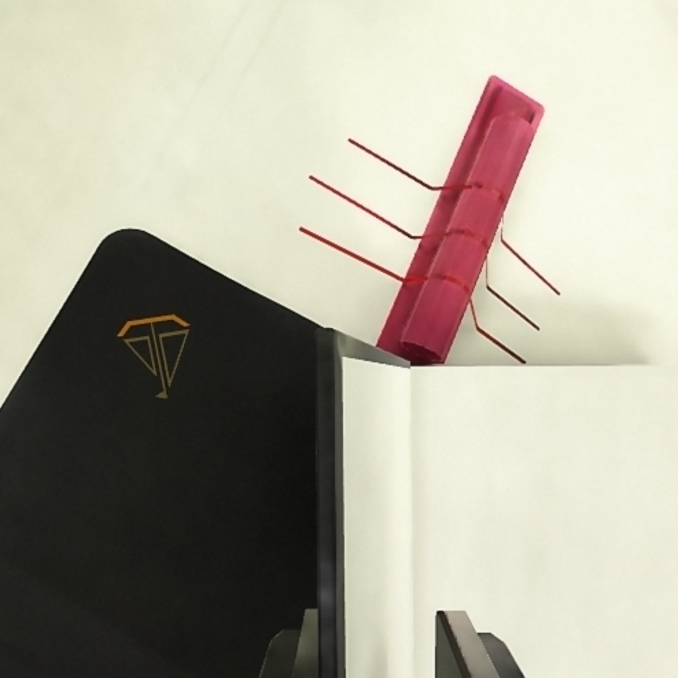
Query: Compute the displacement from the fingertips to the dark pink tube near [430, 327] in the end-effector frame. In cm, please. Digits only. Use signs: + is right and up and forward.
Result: (+3.8, +8.9, +18.2)
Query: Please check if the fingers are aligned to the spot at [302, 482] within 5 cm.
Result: Yes.
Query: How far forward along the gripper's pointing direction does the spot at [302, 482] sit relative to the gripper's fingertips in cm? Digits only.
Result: 18.7
